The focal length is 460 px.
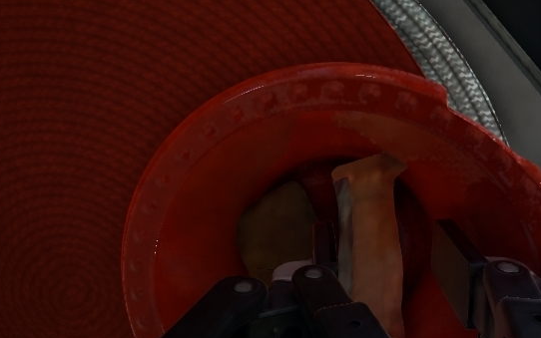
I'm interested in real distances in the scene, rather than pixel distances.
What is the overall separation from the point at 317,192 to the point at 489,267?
8.2cm

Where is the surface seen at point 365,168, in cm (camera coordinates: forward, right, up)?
(17.0, 3.6, 0.0)

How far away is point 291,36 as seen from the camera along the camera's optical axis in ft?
0.59

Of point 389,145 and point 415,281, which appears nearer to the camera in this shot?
point 389,145

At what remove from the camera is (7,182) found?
216 millimetres

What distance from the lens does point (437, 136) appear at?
0.13 m

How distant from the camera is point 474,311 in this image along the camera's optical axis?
0.427 feet

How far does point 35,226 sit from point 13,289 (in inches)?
1.37

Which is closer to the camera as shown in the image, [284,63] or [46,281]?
[284,63]

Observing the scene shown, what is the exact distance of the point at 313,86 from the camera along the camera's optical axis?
133mm

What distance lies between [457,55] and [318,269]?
11.1 centimetres

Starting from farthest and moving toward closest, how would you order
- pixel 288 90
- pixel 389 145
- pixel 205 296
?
pixel 389 145 → pixel 288 90 → pixel 205 296

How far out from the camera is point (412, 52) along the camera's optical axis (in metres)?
0.18

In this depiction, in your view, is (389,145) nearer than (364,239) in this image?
Yes

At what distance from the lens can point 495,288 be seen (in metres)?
0.11

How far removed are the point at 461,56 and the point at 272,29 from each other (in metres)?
0.08

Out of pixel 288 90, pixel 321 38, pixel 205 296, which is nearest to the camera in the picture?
pixel 205 296

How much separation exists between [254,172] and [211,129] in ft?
0.13

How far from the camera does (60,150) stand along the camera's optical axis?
207 millimetres

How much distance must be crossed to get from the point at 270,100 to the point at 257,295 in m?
0.06

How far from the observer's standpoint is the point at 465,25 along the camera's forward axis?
18.5 cm

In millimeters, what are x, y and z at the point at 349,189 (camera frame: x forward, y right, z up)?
(177, 31, -8)

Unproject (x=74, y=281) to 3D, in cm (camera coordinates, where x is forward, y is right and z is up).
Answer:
(22.1, -9.0, -5.2)
